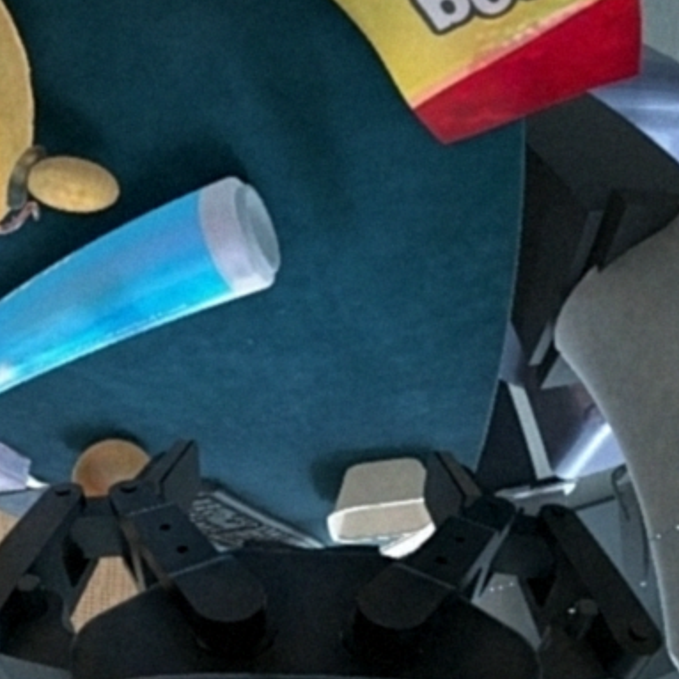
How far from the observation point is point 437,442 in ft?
1.240

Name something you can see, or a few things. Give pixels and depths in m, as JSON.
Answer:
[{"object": "beige food container", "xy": [366, 486], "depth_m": 0.371}]

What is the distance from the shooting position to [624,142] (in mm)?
231

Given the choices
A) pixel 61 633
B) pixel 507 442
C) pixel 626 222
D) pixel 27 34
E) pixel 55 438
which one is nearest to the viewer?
pixel 61 633

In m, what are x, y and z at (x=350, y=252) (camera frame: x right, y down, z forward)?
(0.005, -0.040, 0.188)

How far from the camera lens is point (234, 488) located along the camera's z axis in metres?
0.424

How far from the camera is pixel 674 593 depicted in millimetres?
126

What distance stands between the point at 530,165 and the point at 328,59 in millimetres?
166

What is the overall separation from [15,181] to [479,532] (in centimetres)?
15.8

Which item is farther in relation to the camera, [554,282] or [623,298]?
[554,282]

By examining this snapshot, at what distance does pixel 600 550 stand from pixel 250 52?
0.174 meters

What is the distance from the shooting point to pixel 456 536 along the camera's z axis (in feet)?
0.253

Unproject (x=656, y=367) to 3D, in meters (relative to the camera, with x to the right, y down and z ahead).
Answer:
(0.160, 0.007, 0.164)

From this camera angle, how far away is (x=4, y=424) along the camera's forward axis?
26.3 cm

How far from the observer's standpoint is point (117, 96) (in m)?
0.112

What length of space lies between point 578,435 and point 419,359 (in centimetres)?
26.1

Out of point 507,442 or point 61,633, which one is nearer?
point 61,633

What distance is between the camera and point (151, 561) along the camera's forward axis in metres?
0.063
